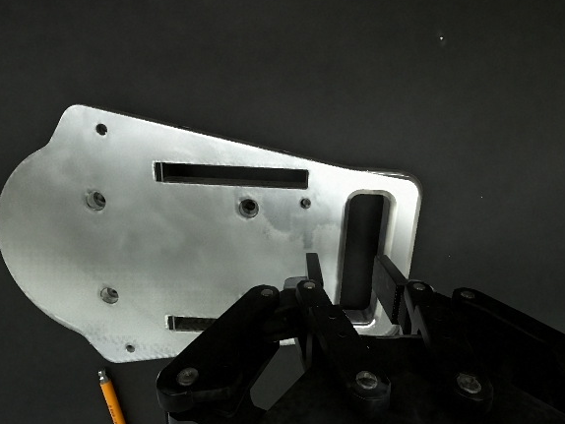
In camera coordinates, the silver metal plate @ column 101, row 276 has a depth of 21.4 centimeters.
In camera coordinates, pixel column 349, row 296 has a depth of 23.1 centimeters.
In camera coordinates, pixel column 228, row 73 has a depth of 19.2 centimeters.
